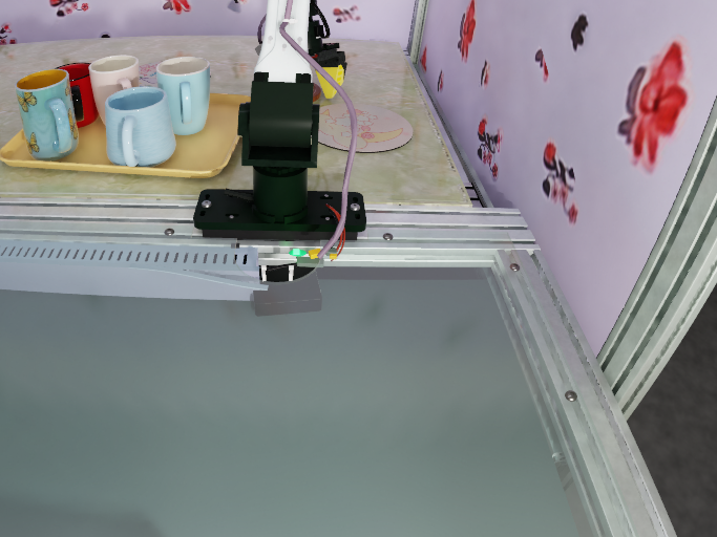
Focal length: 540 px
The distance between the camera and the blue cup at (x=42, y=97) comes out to 62.9 centimetres.
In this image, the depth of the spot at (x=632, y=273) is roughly 45.2 centimetres.
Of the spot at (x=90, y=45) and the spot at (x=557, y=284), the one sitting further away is the spot at (x=90, y=45).
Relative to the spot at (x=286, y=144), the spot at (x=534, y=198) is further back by 8.9 centimetres.
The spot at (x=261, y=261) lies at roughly 62.1 centimetres from the camera.
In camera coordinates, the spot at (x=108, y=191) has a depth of 65.8 centimetres.
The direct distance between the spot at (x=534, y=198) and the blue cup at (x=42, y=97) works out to 67.8 centimetres.
